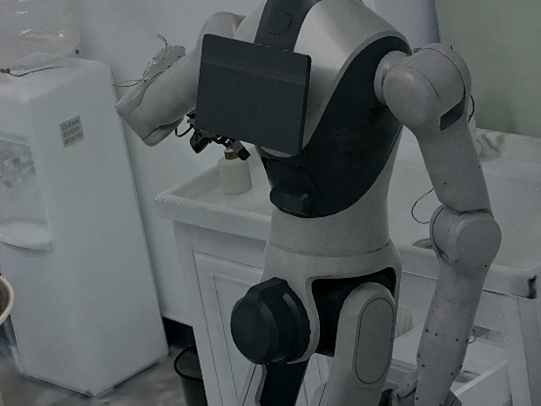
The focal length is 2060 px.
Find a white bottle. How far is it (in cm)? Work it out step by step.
Position in the image: (239, 179)
Edge pixels: (232, 159), (238, 194)
Size in the image = √((238 - 232)² + (194 - 159)²) = 36 px
Physical size ≈ 7.8 cm
Distance = focal length · physical size / size in the image = 2060 · 7.8 / 36 = 446.3 cm
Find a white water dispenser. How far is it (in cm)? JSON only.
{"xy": [48, 171], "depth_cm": 525.5}
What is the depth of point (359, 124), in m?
3.583
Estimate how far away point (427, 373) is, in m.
3.644
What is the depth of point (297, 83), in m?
3.489
